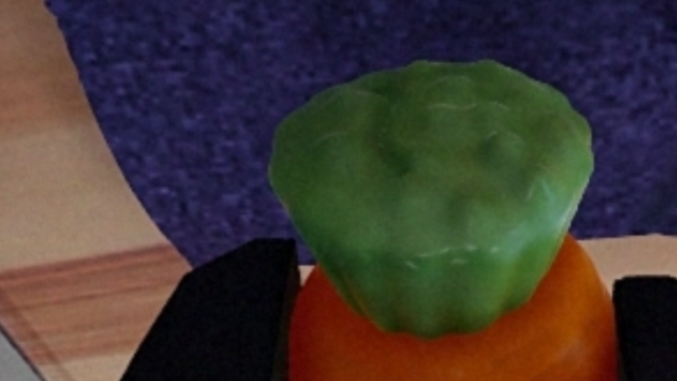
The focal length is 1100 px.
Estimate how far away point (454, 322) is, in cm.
10.4
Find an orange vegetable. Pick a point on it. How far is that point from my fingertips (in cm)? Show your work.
Where the fingertips would meet: at (453, 291), depth ≈ 13.1 cm
Orange vegetable: at (463, 340), depth ≈ 10.6 cm
Ahead = object depth − fingertip depth = 10.6 − 13.1 = -2.5 cm
Right of the fingertips ≈ 0.1 cm
Down from the fingertips ≈ 0.2 cm
Straight-line distance = √(ahead² + right² + down²) = √((-2.5)² + 0.1² + 0.2²) = 2.5 cm
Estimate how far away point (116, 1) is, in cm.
14.7
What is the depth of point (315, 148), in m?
0.103
